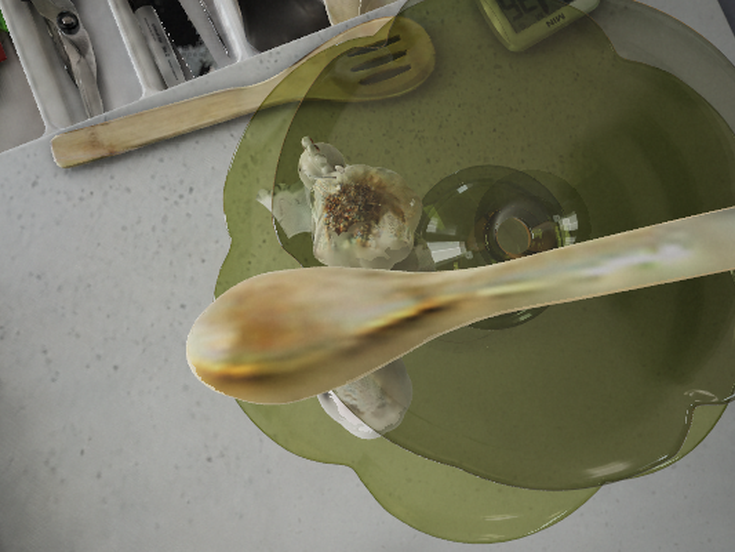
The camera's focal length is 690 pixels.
Question: Depth to the black kitchen scissors at column 86, row 76, please. Report lengths in centimeters.
Answer: about 66.6 cm

Question: Is the wooden spoon at column 237, row 333 more distant from the camera than 51 cm?
Answer: nope

Question: Let me know the depth of pixel column 186, row 35. Report lengths in centimeters.
Answer: about 63.7 cm

Question: How far is the cutlery tray at column 239, row 20 from me, looking through this camera? Report lengths in centimeters.
Answer: about 63.7 cm

